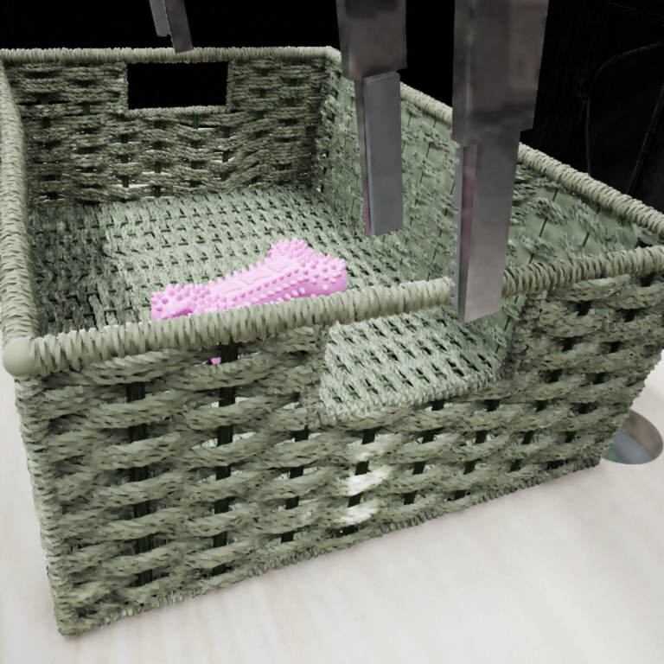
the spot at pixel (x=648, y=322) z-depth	27.0 centimeters
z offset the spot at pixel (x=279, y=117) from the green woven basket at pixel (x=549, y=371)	28.3 centimeters
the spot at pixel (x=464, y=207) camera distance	17.5 centimeters
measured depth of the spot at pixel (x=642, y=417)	36.5 centimeters
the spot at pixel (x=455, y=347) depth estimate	39.4 centimeters
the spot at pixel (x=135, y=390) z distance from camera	19.4 centimeters
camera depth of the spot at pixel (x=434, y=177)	42.9 centimeters
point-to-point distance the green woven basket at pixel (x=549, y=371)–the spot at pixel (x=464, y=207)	12.0 centimeters
